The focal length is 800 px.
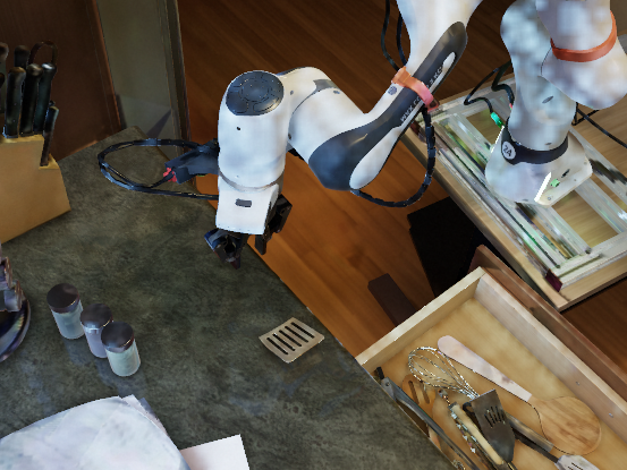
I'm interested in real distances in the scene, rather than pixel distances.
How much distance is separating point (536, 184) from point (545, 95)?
0.197 metres

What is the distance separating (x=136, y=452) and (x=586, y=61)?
2.943 ft

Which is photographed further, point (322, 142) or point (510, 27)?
point (510, 27)

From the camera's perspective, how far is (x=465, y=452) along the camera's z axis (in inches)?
51.23

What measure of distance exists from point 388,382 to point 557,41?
62.0 centimetres

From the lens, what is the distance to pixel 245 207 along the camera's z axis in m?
1.027

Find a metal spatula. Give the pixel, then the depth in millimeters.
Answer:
(506, 435), 1303 millimeters

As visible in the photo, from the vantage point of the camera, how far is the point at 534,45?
1.326m

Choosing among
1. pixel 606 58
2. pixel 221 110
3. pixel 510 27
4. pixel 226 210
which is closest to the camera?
pixel 221 110

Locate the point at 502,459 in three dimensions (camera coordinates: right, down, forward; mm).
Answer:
(304, 360, 1274)

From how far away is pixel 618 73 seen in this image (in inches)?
49.52

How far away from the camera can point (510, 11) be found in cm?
135.6

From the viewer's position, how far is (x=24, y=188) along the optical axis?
1.254 m

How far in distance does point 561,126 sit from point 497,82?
12.68 inches

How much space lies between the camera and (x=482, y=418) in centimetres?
130.2

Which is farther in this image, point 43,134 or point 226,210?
point 43,134

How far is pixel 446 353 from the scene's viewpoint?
140.3 cm

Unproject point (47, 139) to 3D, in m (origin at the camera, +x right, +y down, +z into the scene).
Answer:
(-0.405, -0.145, 1.221)
